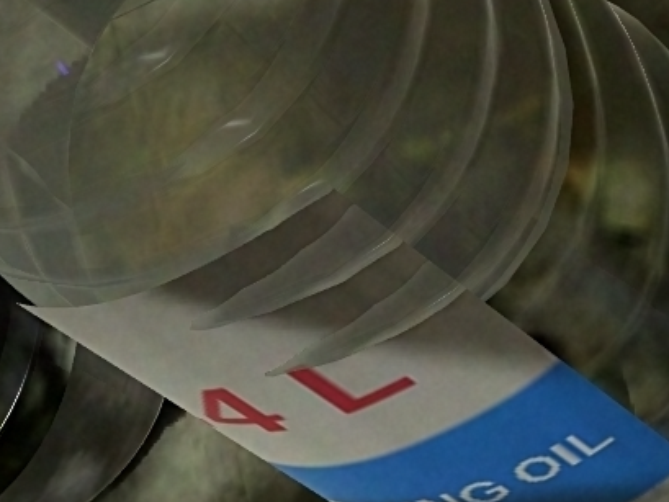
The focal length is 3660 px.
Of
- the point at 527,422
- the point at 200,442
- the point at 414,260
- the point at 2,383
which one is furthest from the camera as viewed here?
the point at 200,442

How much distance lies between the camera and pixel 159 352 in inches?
20.52

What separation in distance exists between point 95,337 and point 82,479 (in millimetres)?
135

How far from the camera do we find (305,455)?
0.554 m

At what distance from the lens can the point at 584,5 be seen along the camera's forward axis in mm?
564

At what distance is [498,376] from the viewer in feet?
1.771

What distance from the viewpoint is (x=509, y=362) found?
0.538 m

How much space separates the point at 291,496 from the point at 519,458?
92 millimetres

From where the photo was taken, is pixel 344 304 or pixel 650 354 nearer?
pixel 344 304

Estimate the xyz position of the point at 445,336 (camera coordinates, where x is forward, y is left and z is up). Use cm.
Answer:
(52.8, -1.6, -1.2)

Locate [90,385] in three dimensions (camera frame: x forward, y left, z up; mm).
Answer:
(633, 42, -23)

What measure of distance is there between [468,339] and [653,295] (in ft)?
0.125

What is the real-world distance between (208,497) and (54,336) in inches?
2.20

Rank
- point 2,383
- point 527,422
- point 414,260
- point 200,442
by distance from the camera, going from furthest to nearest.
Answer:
point 200,442, point 2,383, point 527,422, point 414,260

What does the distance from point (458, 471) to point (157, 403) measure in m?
0.112

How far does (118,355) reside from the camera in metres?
0.526

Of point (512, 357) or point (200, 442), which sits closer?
point (512, 357)

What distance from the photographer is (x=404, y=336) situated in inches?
20.66

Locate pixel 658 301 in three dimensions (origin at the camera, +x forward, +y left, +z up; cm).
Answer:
(55.6, -4.9, -0.8)

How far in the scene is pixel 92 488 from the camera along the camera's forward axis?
2.156ft

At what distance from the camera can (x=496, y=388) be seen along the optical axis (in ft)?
1.778

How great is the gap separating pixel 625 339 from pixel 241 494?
0.387 feet
